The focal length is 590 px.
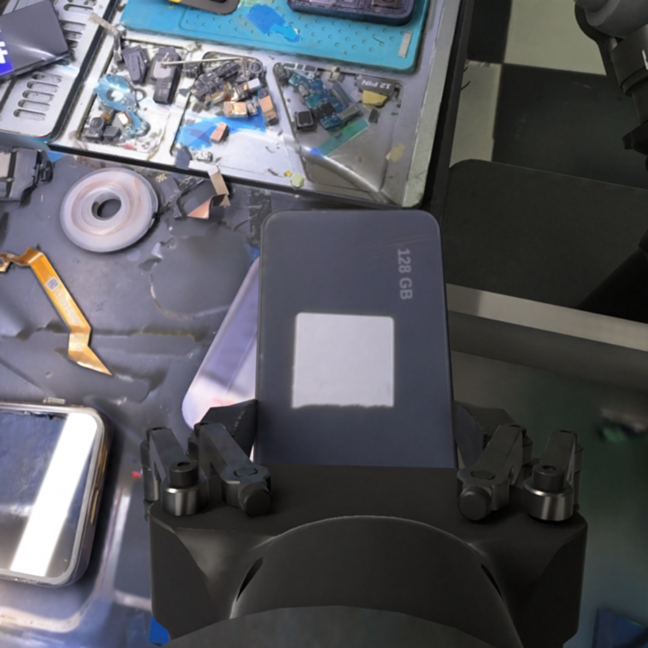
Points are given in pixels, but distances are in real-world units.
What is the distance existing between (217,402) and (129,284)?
0.09 m

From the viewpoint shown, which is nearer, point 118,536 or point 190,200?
point 118,536

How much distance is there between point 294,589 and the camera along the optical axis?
83 millimetres

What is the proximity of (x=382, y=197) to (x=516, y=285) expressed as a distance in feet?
2.26

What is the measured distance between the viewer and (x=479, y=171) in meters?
1.02

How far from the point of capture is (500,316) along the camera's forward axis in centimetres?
34.7

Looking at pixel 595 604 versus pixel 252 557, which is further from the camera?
pixel 595 604

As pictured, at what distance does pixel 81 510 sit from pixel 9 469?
0.134 ft

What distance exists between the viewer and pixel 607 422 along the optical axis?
409mm

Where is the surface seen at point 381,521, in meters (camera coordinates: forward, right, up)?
(0.096, 0.009, -0.032)

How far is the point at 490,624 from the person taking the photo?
0.08m

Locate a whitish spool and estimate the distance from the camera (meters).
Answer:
(104, 235), 0.318 meters

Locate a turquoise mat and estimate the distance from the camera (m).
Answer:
[395,47], 0.346 m

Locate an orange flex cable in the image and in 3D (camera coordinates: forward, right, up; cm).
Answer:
[43,274], at (31.7, -15.1, 2.6)

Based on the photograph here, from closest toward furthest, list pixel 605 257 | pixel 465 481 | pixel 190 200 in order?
pixel 465 481
pixel 190 200
pixel 605 257

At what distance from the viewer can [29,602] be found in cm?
26.7

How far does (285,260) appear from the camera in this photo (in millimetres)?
245

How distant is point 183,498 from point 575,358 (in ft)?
1.05

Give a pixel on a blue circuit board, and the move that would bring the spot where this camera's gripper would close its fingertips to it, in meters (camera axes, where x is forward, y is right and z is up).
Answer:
[114,98], offset (0.103, -0.135, 0.165)

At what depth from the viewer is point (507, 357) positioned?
0.41 meters

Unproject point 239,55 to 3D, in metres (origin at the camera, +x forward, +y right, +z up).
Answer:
(0.353, -0.051, 0.161)
